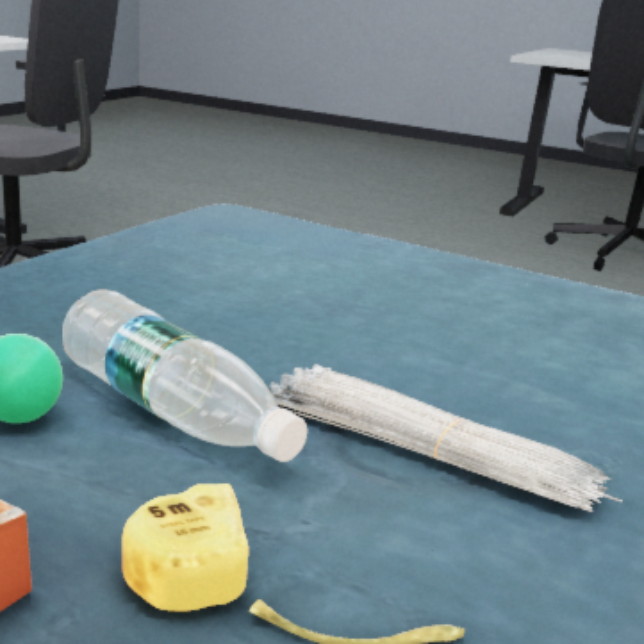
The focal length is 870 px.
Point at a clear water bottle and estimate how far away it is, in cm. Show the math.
Pixel: (198, 386)
Edges: (146, 410), (188, 332)
Apparent span = sqrt((188 - 146)^2 + (410 - 332)^2) = 89 px
True span ≈ 6.2 cm
Depth = focal length * true span / apparent span = 870 * 6.2 / 89 = 60.6 cm
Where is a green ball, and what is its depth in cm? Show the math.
Pixel: (11, 388)
Edges: (16, 333), (16, 422)
Apparent span = 422 - 333 = 89 px
True span ≈ 6.1 cm
Depth = focal length * true span / apparent span = 870 * 6.1 / 89 = 59.6 cm
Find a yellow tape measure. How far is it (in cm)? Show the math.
Pixel: (189, 544)
Edges: (123, 546), (247, 546)
Apparent span = 247 - 123 = 124 px
True span ≈ 6.4 cm
Depth = focal length * true span / apparent span = 870 * 6.4 / 124 = 44.9 cm
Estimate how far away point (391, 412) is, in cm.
61.2
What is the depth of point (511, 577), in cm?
49.1
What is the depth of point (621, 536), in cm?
53.5
